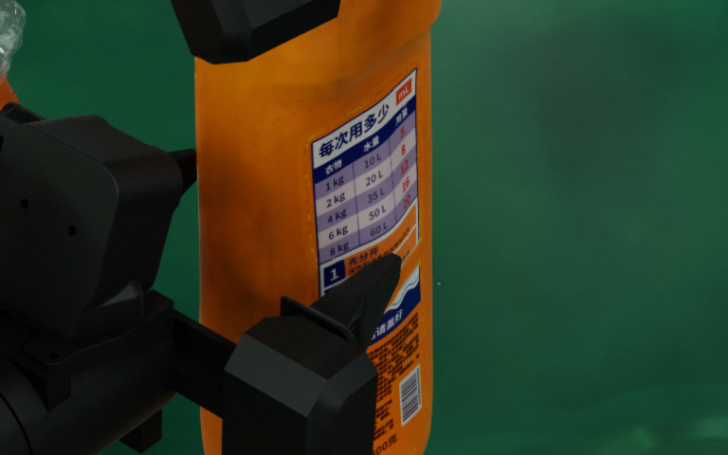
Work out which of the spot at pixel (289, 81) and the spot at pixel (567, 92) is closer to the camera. the spot at pixel (289, 81)
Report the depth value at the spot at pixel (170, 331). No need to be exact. approx. 0.8 m
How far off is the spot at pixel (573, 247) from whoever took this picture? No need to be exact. approx. 1.4 m
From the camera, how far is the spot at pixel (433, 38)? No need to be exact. approx. 1.5 m
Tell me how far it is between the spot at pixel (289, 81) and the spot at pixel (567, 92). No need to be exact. approx. 0.7 m
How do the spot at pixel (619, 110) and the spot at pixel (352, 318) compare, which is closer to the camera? the spot at pixel (352, 318)
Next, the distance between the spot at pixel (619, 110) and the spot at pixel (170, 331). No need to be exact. approx. 0.7 m
